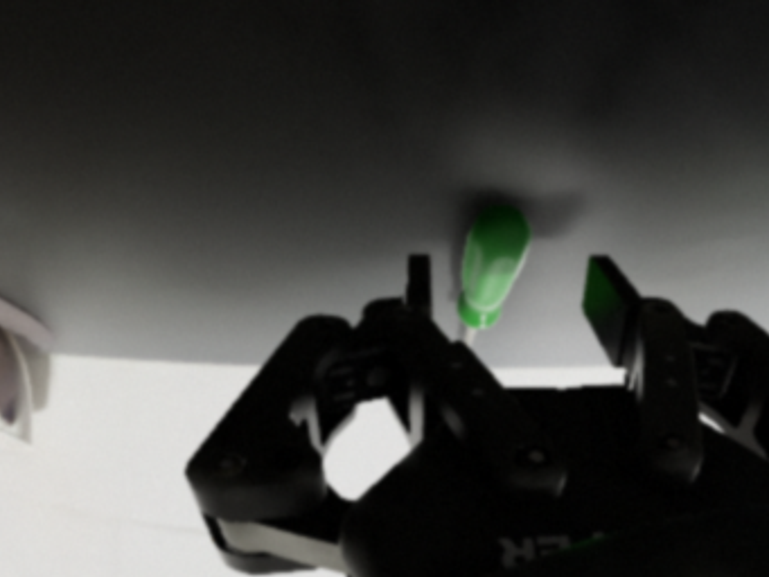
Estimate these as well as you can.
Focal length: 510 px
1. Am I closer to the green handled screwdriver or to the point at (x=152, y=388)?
The green handled screwdriver.
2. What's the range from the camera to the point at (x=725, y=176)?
Around 160 mm.
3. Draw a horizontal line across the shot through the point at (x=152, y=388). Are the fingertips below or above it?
Above.
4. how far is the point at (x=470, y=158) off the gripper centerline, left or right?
Left 15 mm.
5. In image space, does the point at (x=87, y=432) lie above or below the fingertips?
Below.
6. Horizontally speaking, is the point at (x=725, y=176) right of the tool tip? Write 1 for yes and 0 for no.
1
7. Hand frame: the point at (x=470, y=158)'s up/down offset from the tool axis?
Up 38 mm.
